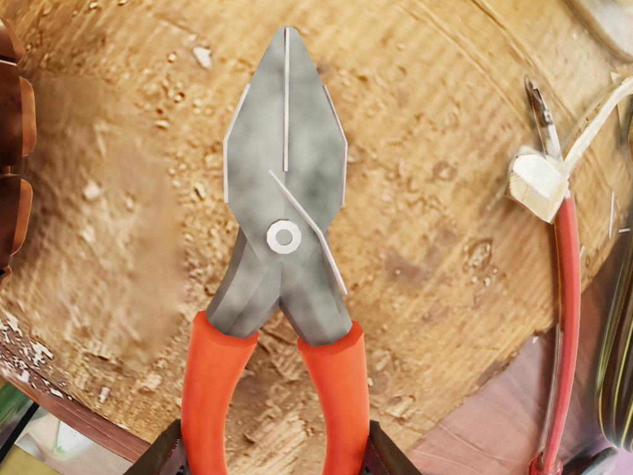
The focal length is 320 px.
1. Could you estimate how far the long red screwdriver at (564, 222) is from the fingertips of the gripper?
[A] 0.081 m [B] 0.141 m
[B] 0.141 m
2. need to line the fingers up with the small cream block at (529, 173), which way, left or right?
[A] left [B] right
[B] right
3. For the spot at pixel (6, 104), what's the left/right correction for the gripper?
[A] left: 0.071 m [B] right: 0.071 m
[A] left: 0.071 m
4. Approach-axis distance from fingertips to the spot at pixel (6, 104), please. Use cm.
0.9 cm
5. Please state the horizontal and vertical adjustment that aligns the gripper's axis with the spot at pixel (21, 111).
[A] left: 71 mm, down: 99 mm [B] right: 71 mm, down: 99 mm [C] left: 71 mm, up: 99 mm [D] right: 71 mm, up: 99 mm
[C] left: 71 mm, up: 99 mm
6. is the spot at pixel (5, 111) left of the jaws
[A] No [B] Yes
[B] Yes
